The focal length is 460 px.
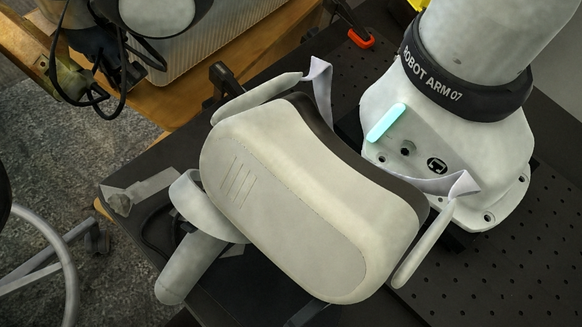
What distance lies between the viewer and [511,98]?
427 millimetres

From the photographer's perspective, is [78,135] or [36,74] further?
[78,135]

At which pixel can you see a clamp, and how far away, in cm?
(331, 10), 68.0 cm

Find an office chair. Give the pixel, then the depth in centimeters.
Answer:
(37, 272), 93.4 centimeters

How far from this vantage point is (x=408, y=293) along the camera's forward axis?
0.496 m

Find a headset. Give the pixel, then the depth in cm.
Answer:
[340, 249], 29.9 cm

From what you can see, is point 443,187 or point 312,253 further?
point 443,187

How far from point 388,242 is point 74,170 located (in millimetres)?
1231

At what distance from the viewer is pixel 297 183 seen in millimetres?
298

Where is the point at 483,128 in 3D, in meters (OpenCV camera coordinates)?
(0.191, -0.035, 0.453)

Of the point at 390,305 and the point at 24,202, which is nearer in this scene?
the point at 390,305

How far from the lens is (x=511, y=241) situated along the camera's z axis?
554 mm

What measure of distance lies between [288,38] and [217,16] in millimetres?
394

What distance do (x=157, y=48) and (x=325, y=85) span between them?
0.255 meters

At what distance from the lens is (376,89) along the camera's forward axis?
53.1cm

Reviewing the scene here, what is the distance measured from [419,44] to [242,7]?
359 millimetres

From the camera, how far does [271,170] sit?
303 mm

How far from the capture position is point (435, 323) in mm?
485

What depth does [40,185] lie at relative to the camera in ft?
4.190

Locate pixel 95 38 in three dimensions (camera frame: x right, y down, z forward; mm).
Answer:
(-222, -142, 519)
